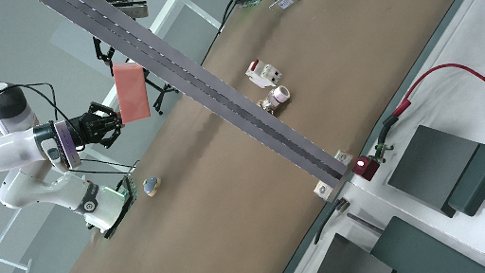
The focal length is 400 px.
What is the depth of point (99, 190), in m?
1.46
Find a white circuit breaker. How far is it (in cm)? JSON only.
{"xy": [259, 75], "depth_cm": 97.3}
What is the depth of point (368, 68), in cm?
70.9
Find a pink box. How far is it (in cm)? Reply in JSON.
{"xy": [134, 101], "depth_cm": 99.3}
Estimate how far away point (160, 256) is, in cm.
101.9
